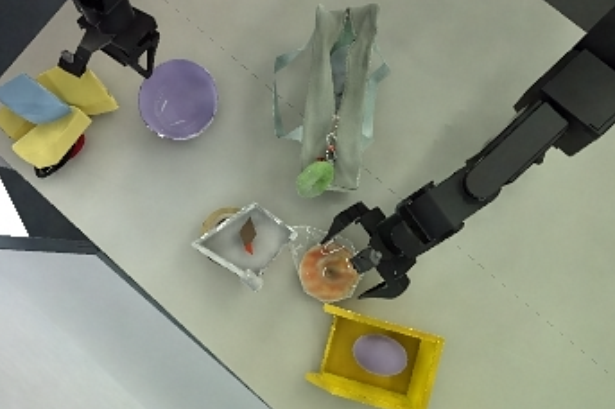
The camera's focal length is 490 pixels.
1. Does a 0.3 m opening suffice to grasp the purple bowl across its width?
Yep
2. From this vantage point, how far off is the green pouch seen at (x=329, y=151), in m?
0.655 m
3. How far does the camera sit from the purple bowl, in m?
0.844 m
